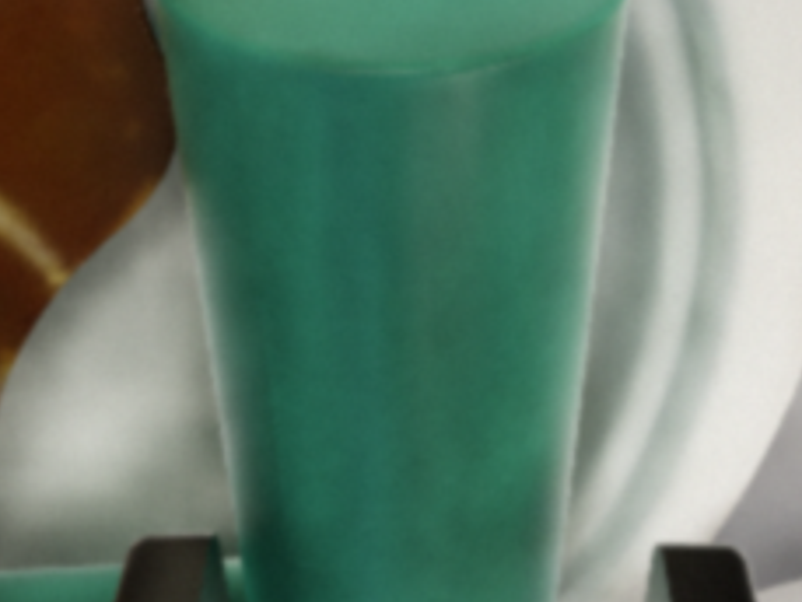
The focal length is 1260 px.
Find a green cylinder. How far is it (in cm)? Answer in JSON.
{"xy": [401, 61], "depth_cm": 6.8}
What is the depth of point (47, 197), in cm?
8.7
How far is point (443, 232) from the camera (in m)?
0.075
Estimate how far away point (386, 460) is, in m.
0.088
